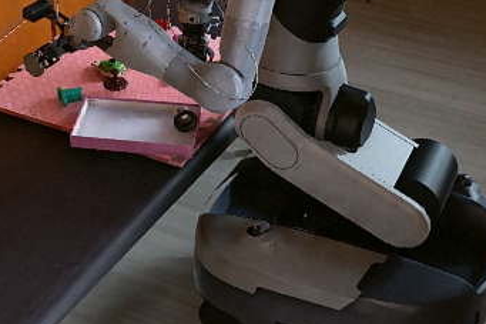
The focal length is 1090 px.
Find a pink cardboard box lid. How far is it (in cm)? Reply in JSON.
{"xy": [130, 124], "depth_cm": 271.2}
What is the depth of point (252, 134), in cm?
254.4
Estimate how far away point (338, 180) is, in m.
2.494
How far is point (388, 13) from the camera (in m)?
4.228
